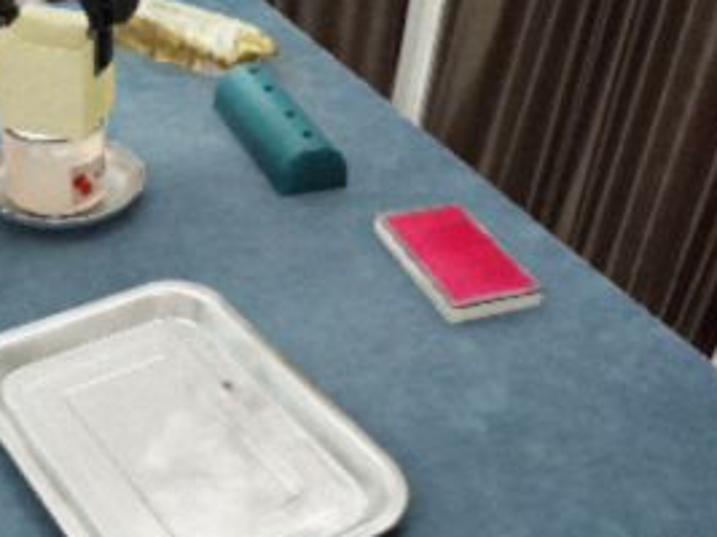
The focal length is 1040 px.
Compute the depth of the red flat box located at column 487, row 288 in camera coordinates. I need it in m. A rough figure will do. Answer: It's 0.76 metres away.
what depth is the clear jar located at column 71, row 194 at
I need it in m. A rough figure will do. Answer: About 0.78 metres.
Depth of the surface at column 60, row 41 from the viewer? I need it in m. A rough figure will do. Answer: I'd say 0.73 metres.
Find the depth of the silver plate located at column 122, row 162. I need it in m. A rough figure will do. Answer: It's roughly 0.86 metres from the lens.
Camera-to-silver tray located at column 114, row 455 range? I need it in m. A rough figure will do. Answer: Its depth is about 0.60 metres.
